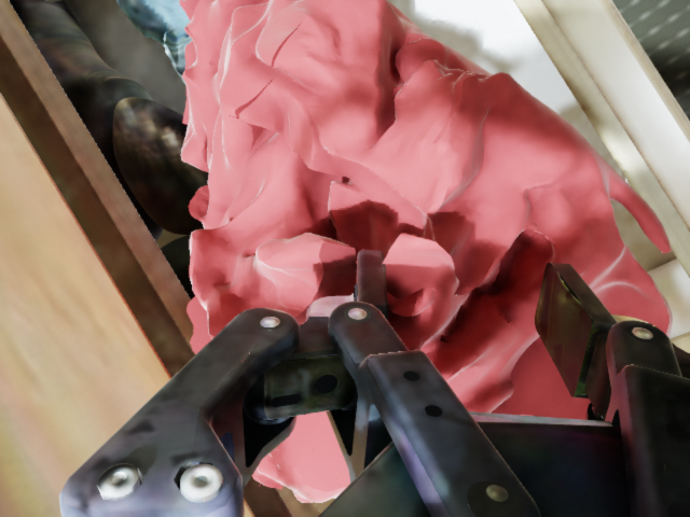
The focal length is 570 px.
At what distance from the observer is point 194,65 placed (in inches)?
10.30

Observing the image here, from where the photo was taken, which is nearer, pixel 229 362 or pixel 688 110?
pixel 229 362

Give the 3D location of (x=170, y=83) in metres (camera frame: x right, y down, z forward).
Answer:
(-0.167, -0.168, 0.546)

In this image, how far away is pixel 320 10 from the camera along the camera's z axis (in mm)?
193

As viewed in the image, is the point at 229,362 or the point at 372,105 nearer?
the point at 229,362

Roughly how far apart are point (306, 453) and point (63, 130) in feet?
0.844

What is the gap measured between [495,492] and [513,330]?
0.390 ft

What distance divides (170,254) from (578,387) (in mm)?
385

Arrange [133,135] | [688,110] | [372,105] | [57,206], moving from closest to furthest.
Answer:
[372,105] < [57,206] < [133,135] < [688,110]

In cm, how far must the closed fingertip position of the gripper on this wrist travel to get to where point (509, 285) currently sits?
3.6

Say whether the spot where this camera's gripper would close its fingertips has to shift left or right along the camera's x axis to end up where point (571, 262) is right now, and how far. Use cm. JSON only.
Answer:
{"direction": "right", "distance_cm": 3.5}

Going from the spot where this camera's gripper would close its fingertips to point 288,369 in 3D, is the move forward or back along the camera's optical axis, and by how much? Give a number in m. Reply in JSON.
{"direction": "back", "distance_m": 0.055}

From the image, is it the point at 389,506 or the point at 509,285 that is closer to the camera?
the point at 389,506

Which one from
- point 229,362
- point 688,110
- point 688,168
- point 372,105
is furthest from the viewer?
point 688,110

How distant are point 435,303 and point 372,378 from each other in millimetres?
70

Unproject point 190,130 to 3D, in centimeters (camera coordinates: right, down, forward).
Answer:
(-8.0, -6.6, 29.4)

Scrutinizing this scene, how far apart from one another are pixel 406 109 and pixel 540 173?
0.048 m

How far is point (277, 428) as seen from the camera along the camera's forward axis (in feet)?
0.398

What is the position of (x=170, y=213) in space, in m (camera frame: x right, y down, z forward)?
(-0.151, -0.039, 0.493)

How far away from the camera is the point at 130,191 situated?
1.686ft

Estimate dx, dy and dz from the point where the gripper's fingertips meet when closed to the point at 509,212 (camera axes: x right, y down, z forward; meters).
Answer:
(0.018, -0.022, 0.010)

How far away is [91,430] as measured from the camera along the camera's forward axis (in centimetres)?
20.7

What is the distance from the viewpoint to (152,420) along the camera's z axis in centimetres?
8.7

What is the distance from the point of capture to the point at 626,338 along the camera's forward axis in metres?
0.119

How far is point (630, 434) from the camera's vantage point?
0.284 feet

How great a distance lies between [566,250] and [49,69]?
1.092ft

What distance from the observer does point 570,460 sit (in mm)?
88
